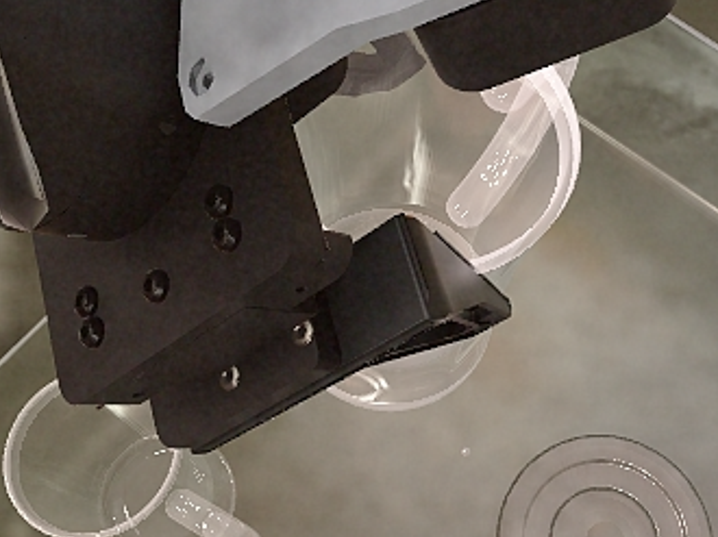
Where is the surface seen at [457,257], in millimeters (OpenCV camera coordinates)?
(20, -2, 201)

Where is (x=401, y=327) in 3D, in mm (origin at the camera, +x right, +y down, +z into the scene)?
(7, 10, 168)

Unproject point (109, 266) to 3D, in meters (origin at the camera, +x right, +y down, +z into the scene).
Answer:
(-0.044, 0.000, 0.181)

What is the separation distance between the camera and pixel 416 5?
134 mm

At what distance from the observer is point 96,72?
0.495 ft

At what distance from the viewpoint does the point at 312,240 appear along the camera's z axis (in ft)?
0.501

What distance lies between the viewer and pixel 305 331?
0.575ft

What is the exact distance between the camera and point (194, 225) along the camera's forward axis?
0.546 feet

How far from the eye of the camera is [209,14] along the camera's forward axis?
155mm

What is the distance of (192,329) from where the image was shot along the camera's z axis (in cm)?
16.4

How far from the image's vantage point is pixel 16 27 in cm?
14.1

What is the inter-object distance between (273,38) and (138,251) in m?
0.051

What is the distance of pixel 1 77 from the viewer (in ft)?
0.248
